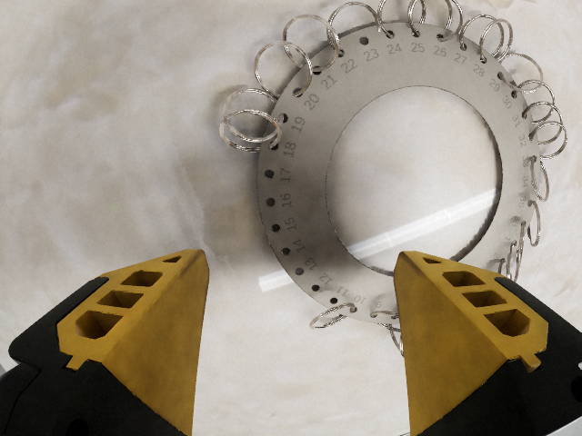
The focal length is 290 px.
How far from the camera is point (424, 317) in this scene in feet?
0.244

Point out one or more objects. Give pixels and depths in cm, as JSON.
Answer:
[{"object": "grey ring", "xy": [486, 91], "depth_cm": 9.9}]

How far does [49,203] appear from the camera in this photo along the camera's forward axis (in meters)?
0.124

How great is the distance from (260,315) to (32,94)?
0.569ft

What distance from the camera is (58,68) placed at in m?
0.102

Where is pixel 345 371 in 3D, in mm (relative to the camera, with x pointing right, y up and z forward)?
(31, -89, 152)

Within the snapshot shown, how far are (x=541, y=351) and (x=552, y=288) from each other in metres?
0.161

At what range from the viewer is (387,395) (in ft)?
0.527

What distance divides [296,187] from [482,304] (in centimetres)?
7.9

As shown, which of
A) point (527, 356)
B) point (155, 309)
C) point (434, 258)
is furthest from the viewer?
point (434, 258)

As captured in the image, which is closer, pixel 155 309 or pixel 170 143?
pixel 155 309

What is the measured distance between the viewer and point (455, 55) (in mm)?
96

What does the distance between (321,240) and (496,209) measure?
0.089 meters

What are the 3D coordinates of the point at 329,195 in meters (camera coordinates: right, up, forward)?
(0.016, 0.009, 0.121)

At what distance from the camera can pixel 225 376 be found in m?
0.156

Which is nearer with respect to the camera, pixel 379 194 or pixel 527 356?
pixel 527 356

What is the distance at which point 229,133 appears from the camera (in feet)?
0.372

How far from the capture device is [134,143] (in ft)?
0.376
